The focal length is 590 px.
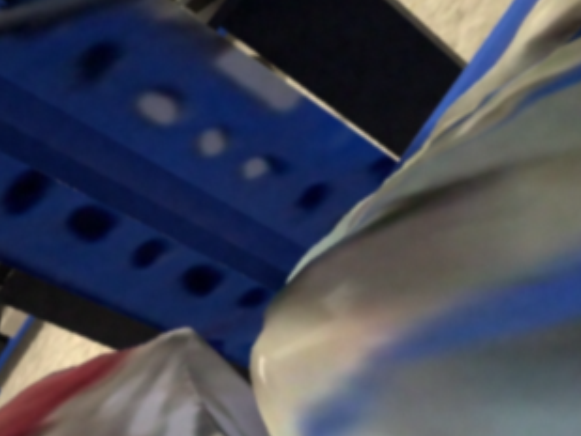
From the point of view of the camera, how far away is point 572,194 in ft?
0.251

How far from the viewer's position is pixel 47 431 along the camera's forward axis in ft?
0.463

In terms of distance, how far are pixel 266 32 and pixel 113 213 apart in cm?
47.9

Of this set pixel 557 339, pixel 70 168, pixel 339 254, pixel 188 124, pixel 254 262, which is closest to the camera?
pixel 557 339

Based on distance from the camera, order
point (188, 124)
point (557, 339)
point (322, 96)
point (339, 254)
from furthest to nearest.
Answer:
point (322, 96) → point (188, 124) → point (339, 254) → point (557, 339)

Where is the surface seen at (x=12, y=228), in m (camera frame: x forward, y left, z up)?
(0.165, 0.078, -0.003)

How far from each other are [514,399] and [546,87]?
55 millimetres

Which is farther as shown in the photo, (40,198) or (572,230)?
(40,198)

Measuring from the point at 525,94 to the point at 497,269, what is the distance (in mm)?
40

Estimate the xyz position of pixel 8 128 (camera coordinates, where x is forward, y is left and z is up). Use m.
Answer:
(0.117, 0.057, 0.018)

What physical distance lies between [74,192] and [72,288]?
3.0 centimetres

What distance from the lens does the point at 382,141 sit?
0.714 metres

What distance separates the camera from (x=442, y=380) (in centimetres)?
6.8

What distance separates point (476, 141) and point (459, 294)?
1.35 inches

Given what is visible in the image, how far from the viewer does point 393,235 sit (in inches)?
3.33

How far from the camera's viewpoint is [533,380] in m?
0.065

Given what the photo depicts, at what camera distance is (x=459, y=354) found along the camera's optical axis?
0.068 meters

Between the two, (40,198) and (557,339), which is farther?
(40,198)

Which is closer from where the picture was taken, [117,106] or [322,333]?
[322,333]

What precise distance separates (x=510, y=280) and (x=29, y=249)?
0.140 meters

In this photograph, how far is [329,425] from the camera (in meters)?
0.072

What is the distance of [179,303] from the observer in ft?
0.628

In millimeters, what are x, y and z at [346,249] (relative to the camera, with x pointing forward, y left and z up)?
(88, -8, -4)
